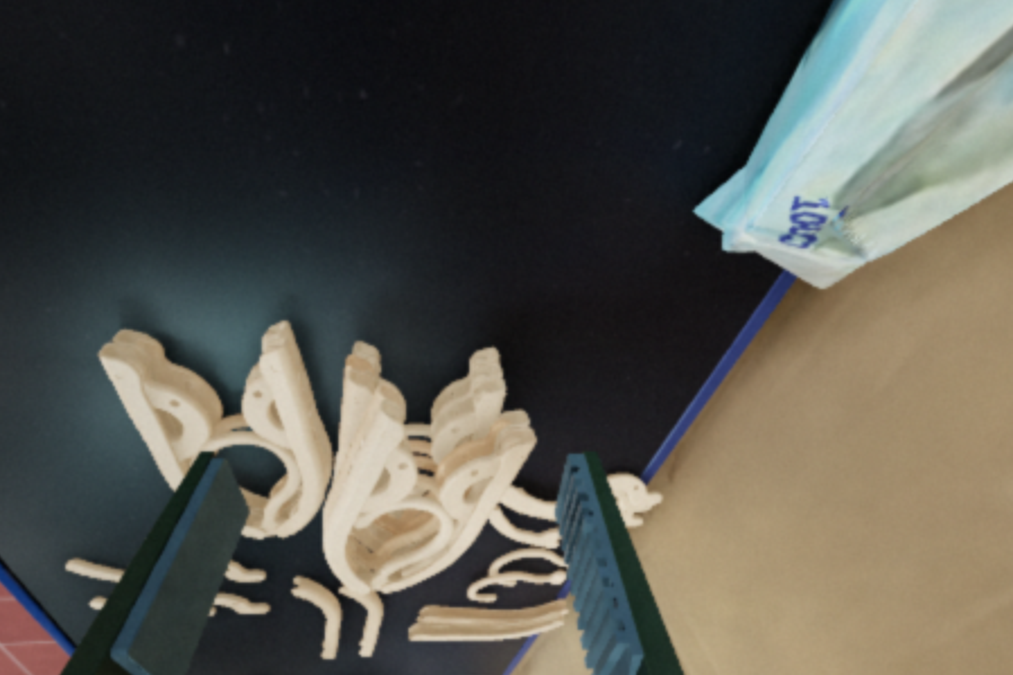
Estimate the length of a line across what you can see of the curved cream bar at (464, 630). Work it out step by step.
Actual span ≈ 12.9 cm
Endpoints: (408, 635), (563, 622)
Span in pixels = √((563 - 408)² + (635 - 622)²) = 156 px
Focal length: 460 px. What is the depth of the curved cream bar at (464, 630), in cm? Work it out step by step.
Distance from the camera = focal length × actual span / span in pixels = 460 × 12.9 / 156 = 38.0 cm
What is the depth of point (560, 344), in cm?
21.9
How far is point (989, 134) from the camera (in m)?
0.125
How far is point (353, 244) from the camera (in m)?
0.174
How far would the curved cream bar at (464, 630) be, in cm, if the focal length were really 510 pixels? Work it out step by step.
Distance from the camera = focal length × actual span / span in pixels = 510 × 12.9 / 156 = 42.2 cm
